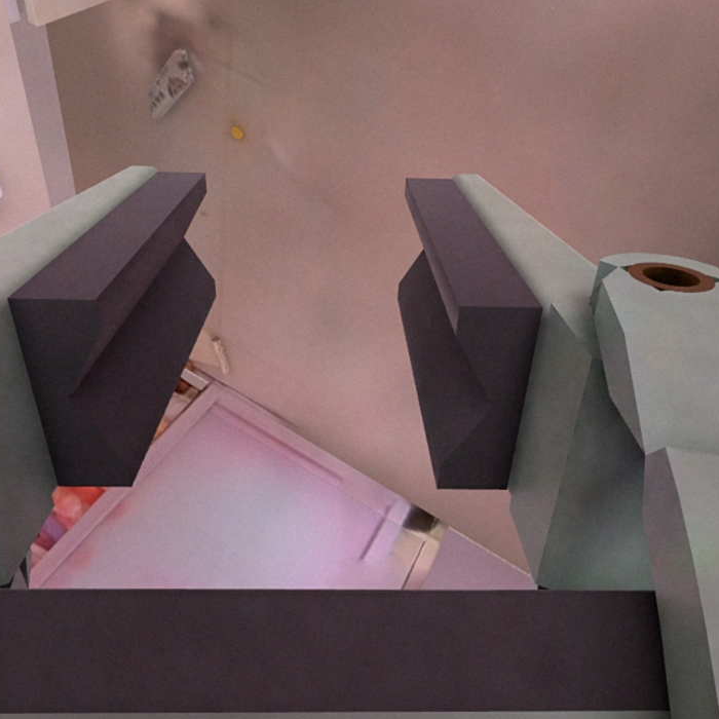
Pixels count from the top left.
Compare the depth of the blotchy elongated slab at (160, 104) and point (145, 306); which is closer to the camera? Point (145, 306) is closer to the camera.
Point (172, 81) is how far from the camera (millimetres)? Somewhere near 1145 millimeters.
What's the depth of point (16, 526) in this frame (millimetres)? Around 54 millimeters.
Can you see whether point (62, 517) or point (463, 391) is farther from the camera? Probably point (62, 517).
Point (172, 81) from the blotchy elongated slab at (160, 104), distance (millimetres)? It comes to 67 millimeters.
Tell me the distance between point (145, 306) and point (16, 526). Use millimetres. Estimated: 33 millimeters.
